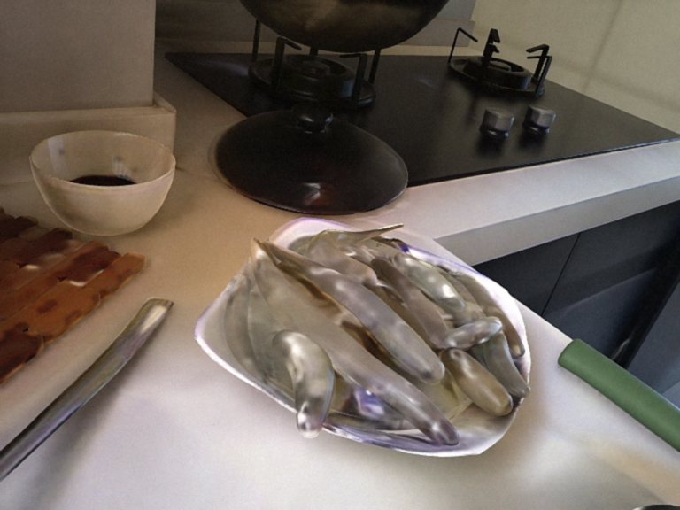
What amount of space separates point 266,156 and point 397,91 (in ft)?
1.318

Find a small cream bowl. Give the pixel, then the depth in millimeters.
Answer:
(90,177), 465 millimeters

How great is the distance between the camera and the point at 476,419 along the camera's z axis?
0.288m

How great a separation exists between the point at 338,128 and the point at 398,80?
381 millimetres

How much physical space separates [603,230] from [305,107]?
0.476 meters

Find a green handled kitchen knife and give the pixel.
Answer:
[629, 389]

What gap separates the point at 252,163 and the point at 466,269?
23.9 cm

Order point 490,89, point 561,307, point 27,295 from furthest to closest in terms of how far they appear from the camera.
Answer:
point 490,89, point 561,307, point 27,295

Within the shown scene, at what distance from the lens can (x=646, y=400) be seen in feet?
1.206

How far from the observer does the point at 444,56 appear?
115.4 centimetres

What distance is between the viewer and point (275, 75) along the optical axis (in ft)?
2.434

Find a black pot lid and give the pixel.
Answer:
[337,166]

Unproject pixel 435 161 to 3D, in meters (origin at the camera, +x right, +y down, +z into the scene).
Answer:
(0.107, -0.105, 0.669)

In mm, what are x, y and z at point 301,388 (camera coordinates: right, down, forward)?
(-17, 59, 263)

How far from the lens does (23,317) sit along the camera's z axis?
337 millimetres

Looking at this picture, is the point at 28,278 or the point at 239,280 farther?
the point at 28,278

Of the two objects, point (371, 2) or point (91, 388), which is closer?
point (91, 388)

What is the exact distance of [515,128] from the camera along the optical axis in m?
0.836

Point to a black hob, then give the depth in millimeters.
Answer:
(468, 101), 910 millimeters

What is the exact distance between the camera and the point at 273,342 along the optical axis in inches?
11.35

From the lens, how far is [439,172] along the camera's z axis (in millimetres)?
644
